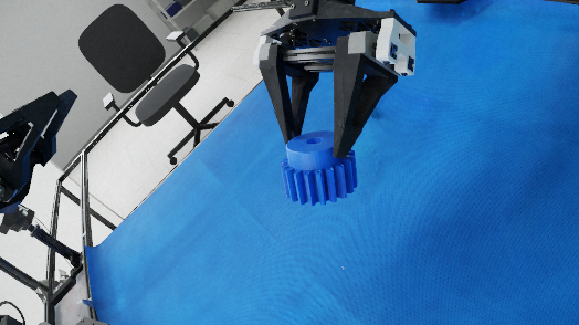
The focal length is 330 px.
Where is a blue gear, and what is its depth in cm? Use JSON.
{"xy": [305, 155], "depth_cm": 25.6}
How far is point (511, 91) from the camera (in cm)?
32.2
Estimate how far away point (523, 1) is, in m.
0.374
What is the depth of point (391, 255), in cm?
29.4
